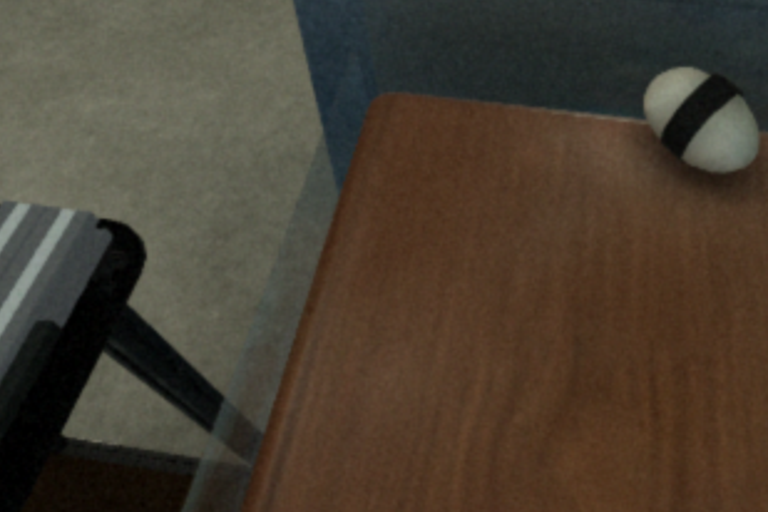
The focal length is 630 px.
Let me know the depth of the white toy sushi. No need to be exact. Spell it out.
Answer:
Ten inches.
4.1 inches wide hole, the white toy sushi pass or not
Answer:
Yep.
